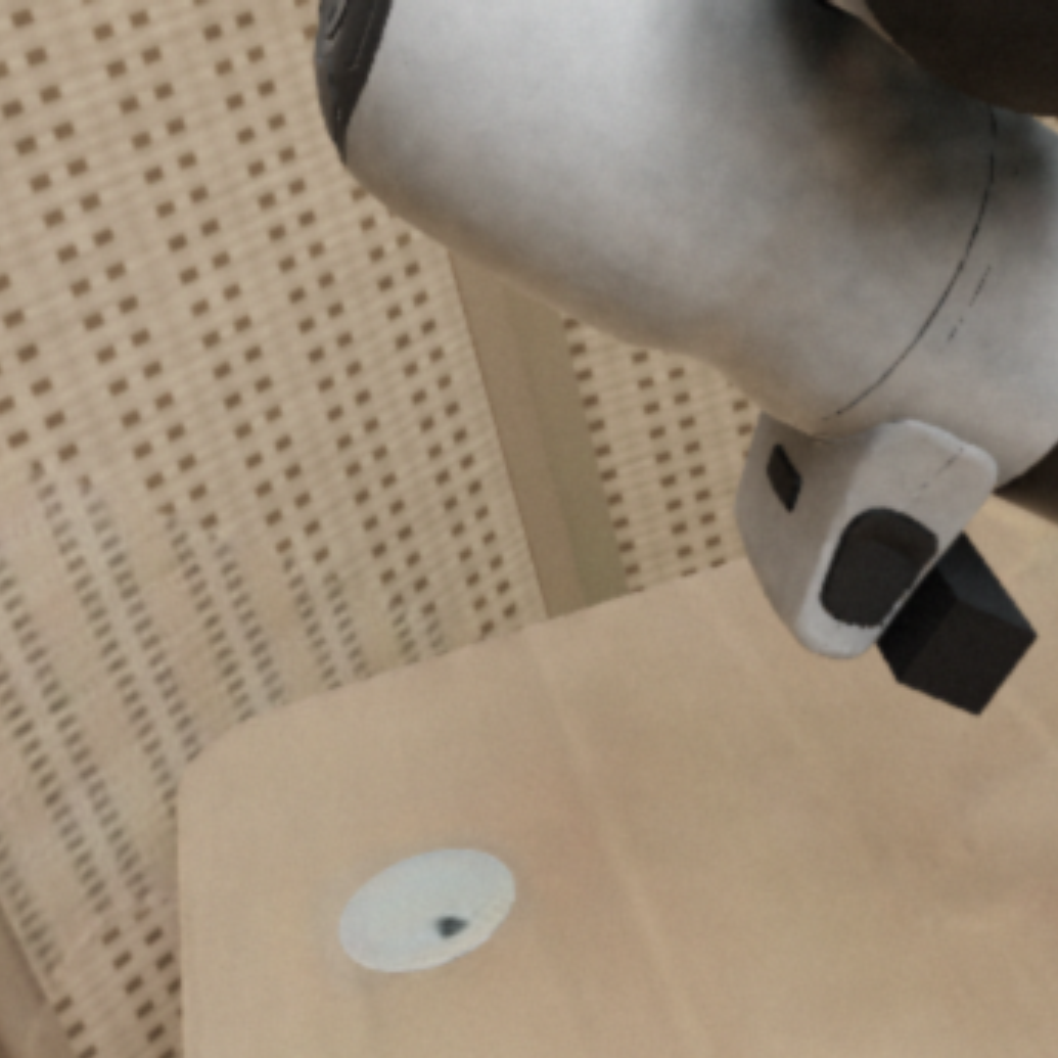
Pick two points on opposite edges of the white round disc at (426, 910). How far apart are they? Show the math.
Real size ≈ 7.2 cm
Opposite edges: (343, 952), (508, 870)
Size in pixels = √((508 − 343)² + (952 − 870)²) = 184 px
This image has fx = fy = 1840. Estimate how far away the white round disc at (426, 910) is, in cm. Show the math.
Distance from the camera = focal length × real size / size in pixels = 1840 × 7.2 / 184 = 72.0 cm
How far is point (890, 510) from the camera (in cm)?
41.8
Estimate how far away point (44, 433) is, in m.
0.95
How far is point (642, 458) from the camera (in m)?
1.26
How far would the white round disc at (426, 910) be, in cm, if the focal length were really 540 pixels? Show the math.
Distance from the camera = focal length × real size / size in pixels = 540 × 7.2 / 184 = 21.1 cm
